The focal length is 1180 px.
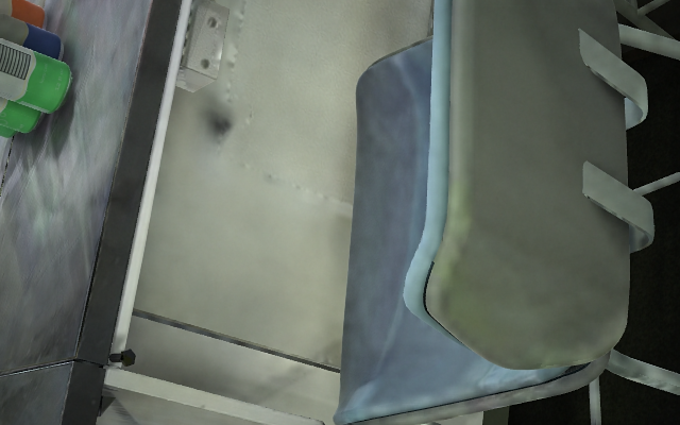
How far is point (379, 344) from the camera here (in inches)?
54.56

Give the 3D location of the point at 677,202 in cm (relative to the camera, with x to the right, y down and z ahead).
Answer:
(54.1, -1.6, 190.0)

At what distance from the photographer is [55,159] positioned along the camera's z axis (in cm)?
140.9

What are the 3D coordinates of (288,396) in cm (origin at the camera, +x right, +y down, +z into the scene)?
(-7.7, 27.4, 175.9)

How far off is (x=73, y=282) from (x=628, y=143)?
111.4 centimetres

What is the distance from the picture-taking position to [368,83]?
1.500 metres

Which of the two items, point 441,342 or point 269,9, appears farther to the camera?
point 269,9

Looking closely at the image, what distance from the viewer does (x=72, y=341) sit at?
1203 mm

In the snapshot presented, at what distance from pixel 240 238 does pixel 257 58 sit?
287 millimetres

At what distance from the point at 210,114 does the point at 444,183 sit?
912mm

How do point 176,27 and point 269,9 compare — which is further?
point 269,9

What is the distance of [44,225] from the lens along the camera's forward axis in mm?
1374

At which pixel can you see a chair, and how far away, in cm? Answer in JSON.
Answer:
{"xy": [522, 224], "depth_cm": 95.5}

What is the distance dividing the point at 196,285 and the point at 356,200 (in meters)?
0.300

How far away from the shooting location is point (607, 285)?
1.087 m

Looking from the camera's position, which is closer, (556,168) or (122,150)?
(556,168)

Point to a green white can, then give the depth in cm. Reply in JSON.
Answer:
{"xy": [45, 90], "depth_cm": 141.6}

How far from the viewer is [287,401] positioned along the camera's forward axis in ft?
5.765

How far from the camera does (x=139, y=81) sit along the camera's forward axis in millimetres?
1281
